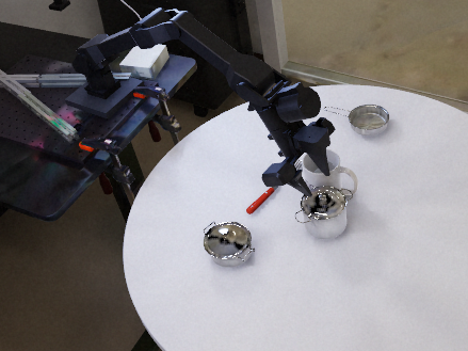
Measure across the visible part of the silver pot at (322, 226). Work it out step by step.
True size ~ 8.6 cm
Edge pixels: (305, 227), (346, 221)
Size in pixels = sqrt((346 - 305)**2 + (227 - 221)**2) = 41 px
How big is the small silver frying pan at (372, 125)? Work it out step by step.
True size ~ 9.9 cm
Edge pixels: (348, 120), (389, 120)
Size in pixels = 389 - 348 = 41 px
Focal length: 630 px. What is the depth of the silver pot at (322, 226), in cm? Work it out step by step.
Distance from the camera = focal length * true size / size in pixels = 630 * 8.6 / 41 = 132.1 cm
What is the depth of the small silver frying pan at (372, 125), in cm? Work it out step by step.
Distance from the camera = focal length * true size / size in pixels = 630 * 9.9 / 41 = 152.1 cm
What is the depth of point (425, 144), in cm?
148.6
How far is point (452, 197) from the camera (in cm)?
135.4
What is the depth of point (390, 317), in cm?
116.1
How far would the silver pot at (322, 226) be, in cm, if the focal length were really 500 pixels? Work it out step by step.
Distance from the camera = focal length * true size / size in pixels = 500 * 8.6 / 41 = 104.9 cm
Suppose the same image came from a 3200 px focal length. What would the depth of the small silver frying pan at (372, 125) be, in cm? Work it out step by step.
Distance from the camera = focal length * true size / size in pixels = 3200 * 9.9 / 41 = 772.7 cm
